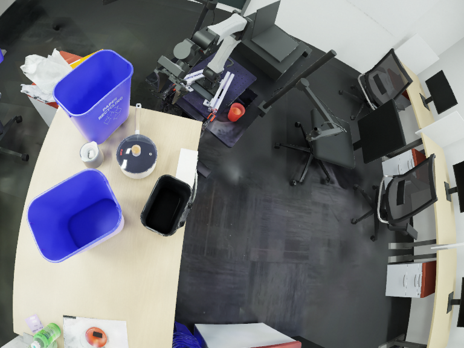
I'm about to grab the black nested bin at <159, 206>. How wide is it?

0.141 meters

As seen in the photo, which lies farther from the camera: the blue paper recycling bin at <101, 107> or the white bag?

the white bag

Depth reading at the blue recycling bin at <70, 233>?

0.744 meters

